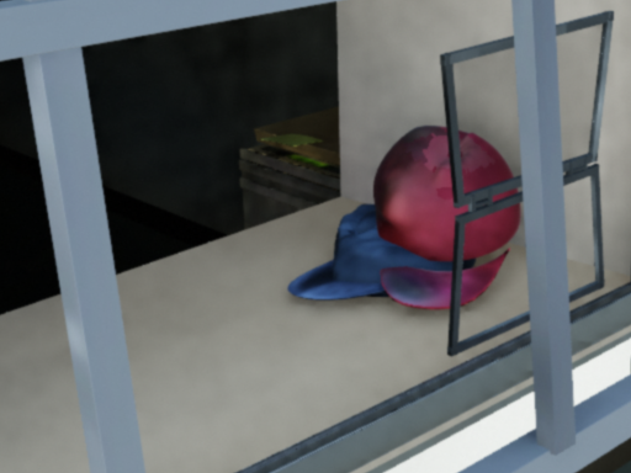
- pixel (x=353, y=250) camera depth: 1.46 metres
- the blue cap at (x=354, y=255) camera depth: 1.45 metres
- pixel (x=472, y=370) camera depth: 1.20 metres
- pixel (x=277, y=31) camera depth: 3.19 metres
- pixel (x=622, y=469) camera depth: 2.48 metres
